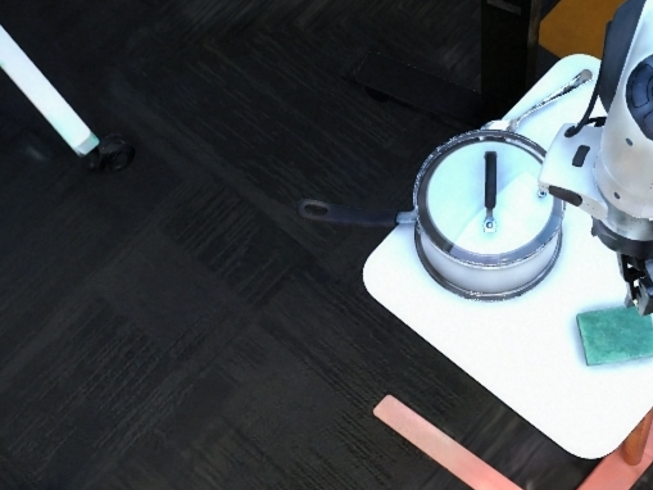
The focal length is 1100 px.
Query: From the camera's point of view, which is nearer: pixel (x=31, y=234) or the silver spoon seen at (x=589, y=76)?
Result: the silver spoon seen at (x=589, y=76)
Query: From the camera's point of view, which is nearer: the silver pot seen at (x=515, y=282) or pixel (x=234, y=404)?
Result: the silver pot seen at (x=515, y=282)
Query: From the camera's point of view, which is nearer: pixel (x=388, y=186) or the glass pot lid seen at (x=502, y=198)?
Result: the glass pot lid seen at (x=502, y=198)
Query: From the camera's point of view, which is nearer: the green sponge seen at (x=611, y=344) or pixel (x=32, y=438)?
Result: the green sponge seen at (x=611, y=344)
Query: Give me the range from the camera to pixel (x=403, y=261).
Result: about 1.30 meters
Query: Depth reading at pixel (x=635, y=284)?
Result: about 1.25 meters
Query: distance from the silver pot seen at (x=515, y=282) to the silver spoon seen at (x=589, y=76)?
Result: about 0.30 meters
Query: Tell me how far into the scene pixel (x=448, y=427) sits, measured from the camera.
Result: about 1.84 meters
